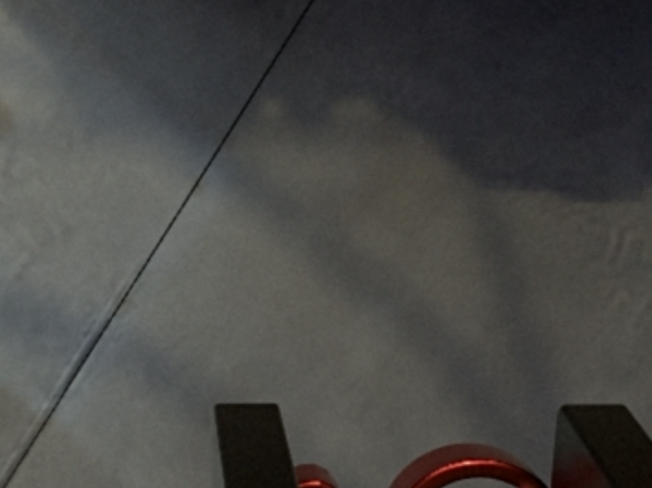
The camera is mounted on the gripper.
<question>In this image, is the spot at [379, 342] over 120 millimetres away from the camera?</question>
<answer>yes</answer>
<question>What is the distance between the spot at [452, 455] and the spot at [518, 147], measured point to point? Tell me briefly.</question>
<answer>122 millimetres or so.</answer>
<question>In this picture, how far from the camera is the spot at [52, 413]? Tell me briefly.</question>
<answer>Around 267 millimetres.</answer>
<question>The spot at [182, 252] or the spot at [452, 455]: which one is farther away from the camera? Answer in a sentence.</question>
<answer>The spot at [182, 252] lies farther out.</answer>
